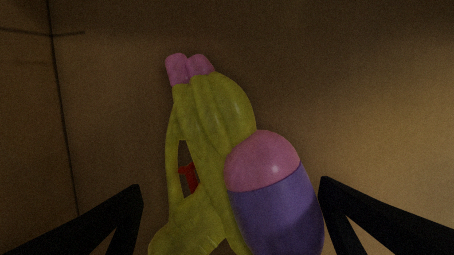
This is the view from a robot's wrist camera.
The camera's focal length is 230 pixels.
tcp to the spot at (248, 13) along the approach axis, how far
(Unit: mm) Leave out the unit.
36
In the approach direction, what's the distance between the fingertips and the spot at (249, 72) (mm)? Leave out the unit.
29
Along the gripper's pointing direction, would the spot at (135, 67) lie beyond a 70mm advance? Yes or no?
No
Is the spot at (249, 72) on the gripper's right or left side?
right
vertical gripper-frame offset to the spot at (249, 72) (mm)?
up by 52
Which way should I jog the tool to line it up with the spot at (135, 67), left or right?
left
wrist view, how much up or down to line the jaws with the spot at (248, 13) (mm)?
up by 79
